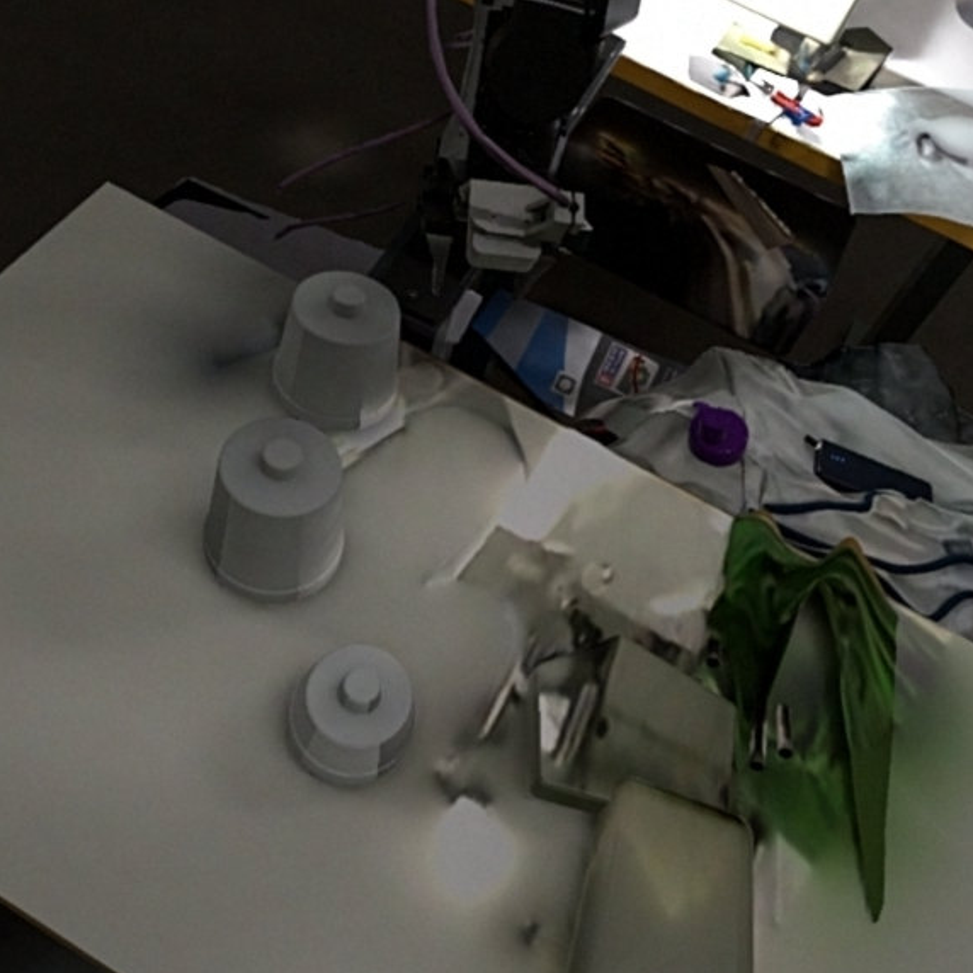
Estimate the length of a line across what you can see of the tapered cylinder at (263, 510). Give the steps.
True span ≈ 11.1 cm
Endpoints: (209, 510), (341, 510)
Span in pixels = 341 − 209 = 132 px
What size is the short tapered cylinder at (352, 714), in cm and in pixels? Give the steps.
True span ≈ 10.8 cm
Endpoints: (352, 644), (352, 783)
Span in pixels = 783 − 644 = 139 px
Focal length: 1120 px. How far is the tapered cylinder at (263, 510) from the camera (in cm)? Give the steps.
Depth = focal length × true span / span in pixels = 1120 × 11.1 / 132 = 94.2 cm
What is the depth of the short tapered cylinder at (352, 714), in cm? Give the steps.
Depth = focal length × true span / span in pixels = 1120 × 10.8 / 139 = 87.0 cm
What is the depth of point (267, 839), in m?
0.874
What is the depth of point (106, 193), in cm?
124.5
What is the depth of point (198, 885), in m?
0.846
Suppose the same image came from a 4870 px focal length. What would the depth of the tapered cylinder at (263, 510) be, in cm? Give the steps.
Depth = focal length × true span / span in pixels = 4870 × 11.1 / 132 = 409.5 cm
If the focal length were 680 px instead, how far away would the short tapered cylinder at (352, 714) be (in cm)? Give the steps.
Depth = focal length × true span / span in pixels = 680 × 10.8 / 139 = 52.8 cm
